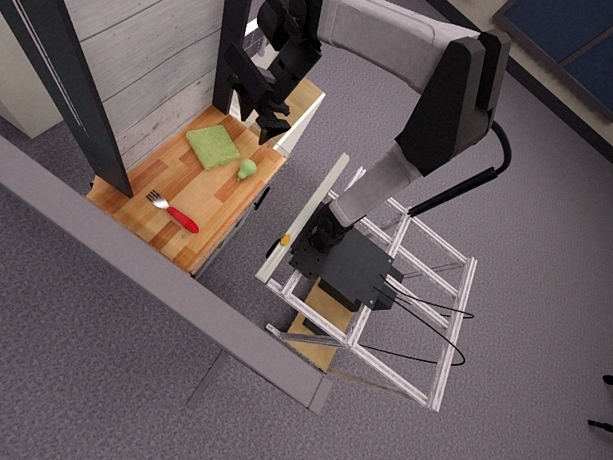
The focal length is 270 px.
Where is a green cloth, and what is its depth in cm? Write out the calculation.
Pixel: (210, 142)
Opposite edges: (203, 128), (223, 163)
Apparent span = √((223 - 203)² + (163 - 128)²) = 40 px
Real span ≈ 10.6 cm
Depth = focal length × real span / apparent span = 270 × 10.6 / 40 = 71.5 cm
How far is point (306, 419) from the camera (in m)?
1.10
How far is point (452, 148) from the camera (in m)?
0.28
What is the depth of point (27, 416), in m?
0.84
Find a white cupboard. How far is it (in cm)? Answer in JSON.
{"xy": [296, 125], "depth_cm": 94.8}
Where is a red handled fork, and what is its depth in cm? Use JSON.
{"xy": [161, 204], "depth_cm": 58.9}
